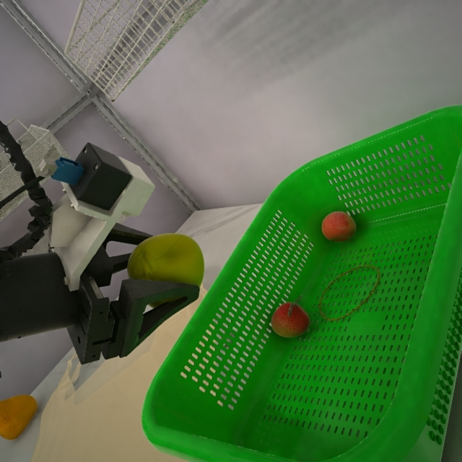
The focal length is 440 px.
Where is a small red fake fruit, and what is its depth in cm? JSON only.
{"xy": [290, 324], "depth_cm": 46.3}
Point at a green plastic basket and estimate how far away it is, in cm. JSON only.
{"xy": [172, 401], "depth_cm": 40.5}
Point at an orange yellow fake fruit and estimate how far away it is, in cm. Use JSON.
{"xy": [13, 408], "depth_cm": 81.4}
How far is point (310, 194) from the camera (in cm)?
57.0
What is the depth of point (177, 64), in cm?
75.0
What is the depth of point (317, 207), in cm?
57.5
